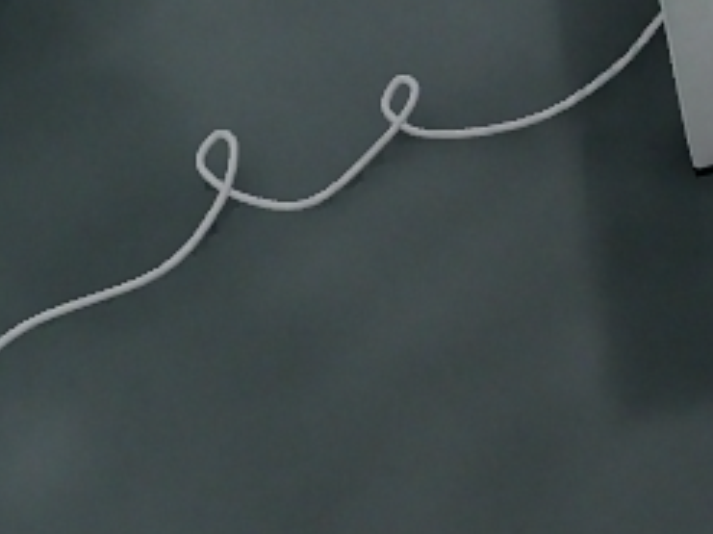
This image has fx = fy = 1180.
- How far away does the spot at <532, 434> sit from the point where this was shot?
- 35.1 in
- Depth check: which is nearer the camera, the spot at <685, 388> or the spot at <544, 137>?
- The spot at <685, 388>
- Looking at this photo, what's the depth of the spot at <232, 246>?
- 46.9 in
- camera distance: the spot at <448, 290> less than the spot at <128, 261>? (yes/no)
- Yes
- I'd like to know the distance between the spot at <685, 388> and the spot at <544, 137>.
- 14.2 in
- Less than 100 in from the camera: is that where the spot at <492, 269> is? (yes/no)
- Yes
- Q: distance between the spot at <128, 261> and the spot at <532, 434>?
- 20.2 in
